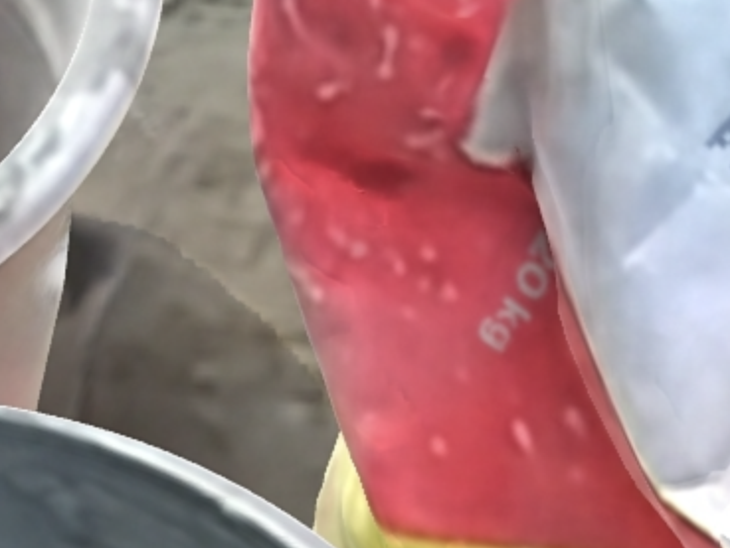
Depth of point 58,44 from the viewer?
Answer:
about 152.5 cm
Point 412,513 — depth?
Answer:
about 112.5 cm
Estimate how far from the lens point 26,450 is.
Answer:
about 114.0 cm
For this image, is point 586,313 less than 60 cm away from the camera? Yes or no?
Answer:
no
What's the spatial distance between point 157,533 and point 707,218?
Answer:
about 18.1 cm
